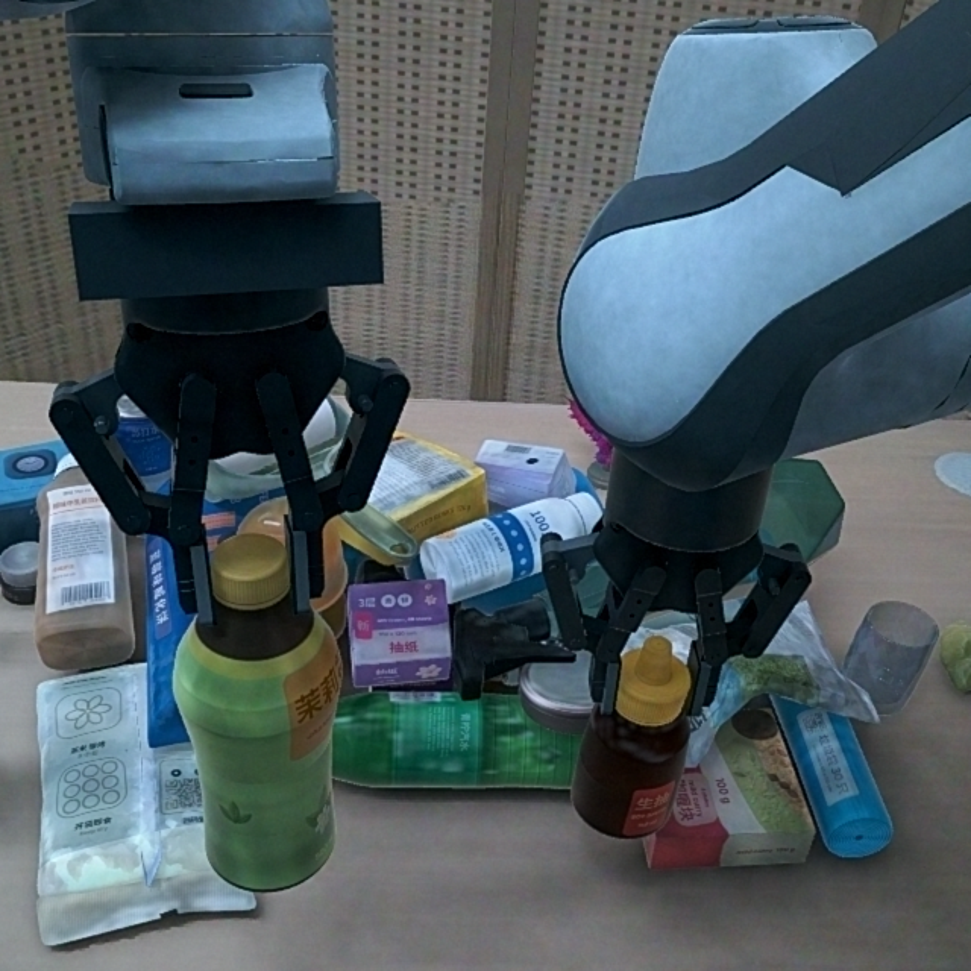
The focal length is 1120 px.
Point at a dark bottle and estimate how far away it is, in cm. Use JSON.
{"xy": [609, 794], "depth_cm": 61.8}
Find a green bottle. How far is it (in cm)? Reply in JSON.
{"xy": [252, 801], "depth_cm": 49.3}
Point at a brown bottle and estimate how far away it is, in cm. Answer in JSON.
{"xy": [96, 572], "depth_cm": 76.6}
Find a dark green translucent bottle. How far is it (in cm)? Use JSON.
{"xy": [481, 656], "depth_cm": 71.4}
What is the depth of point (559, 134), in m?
1.692
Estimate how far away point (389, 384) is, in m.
0.431
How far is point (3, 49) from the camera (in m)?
1.509
